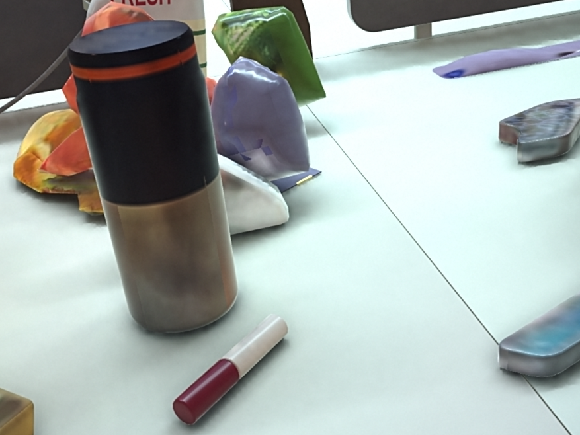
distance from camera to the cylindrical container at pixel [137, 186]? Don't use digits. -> four hundred nine millimetres
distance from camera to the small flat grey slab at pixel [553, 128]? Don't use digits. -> six hundred twenty-six millimetres
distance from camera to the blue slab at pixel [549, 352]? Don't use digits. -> three hundred eighty-five millimetres
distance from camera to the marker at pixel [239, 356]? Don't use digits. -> four hundred ten millimetres
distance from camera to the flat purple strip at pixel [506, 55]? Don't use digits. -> eight hundred thirty-five millimetres
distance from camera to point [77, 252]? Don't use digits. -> five hundred sixty-five millimetres
